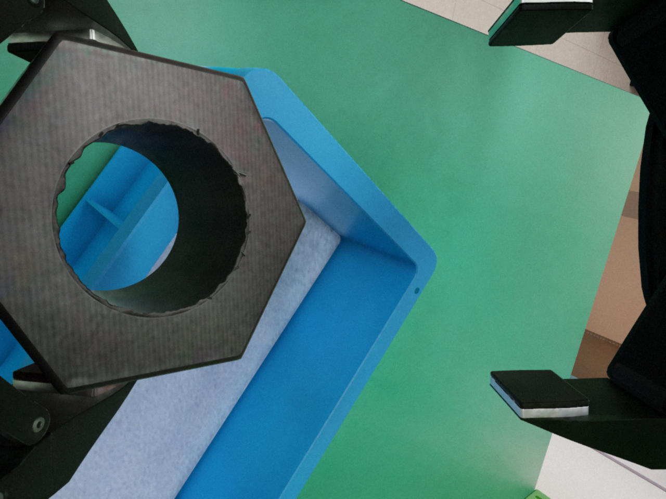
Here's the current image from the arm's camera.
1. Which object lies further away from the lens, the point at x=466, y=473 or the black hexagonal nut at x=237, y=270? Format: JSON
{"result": "point at x=466, y=473"}
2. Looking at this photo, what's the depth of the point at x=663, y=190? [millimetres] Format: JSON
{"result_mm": 167}
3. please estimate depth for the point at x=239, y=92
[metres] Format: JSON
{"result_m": 0.141}
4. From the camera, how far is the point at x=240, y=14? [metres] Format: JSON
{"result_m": 0.340}
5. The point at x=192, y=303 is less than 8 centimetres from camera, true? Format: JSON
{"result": false}
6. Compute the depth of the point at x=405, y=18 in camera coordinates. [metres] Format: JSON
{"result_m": 0.438}
